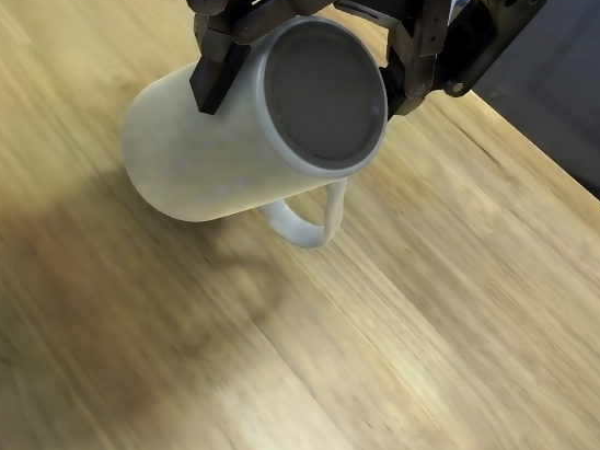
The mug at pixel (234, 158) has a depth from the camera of 26.9 cm.
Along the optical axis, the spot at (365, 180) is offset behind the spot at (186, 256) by 10.9 cm.
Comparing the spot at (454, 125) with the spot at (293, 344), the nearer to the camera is the spot at (293, 344).
